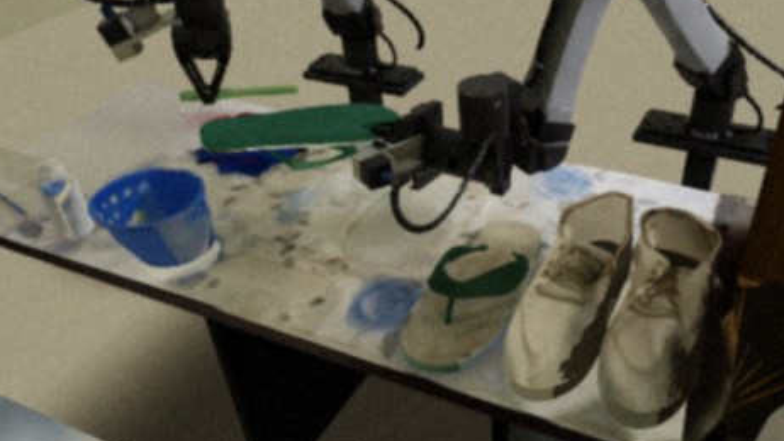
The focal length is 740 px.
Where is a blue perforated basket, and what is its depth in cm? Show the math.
Location: (158, 229)
Endpoints: (105, 227), (210, 209)
Size in pixels = √((210 − 105)² + (227 − 209)²) = 107 px
Real size ≈ 12.5 cm
Depth = focal length × real size / size in pixels = 740 × 12.5 / 107 = 86.4 cm
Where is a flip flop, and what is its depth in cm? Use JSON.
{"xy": [479, 295], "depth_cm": 81.9}
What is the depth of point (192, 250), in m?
0.94
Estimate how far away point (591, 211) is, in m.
0.88
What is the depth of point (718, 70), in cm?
102.3
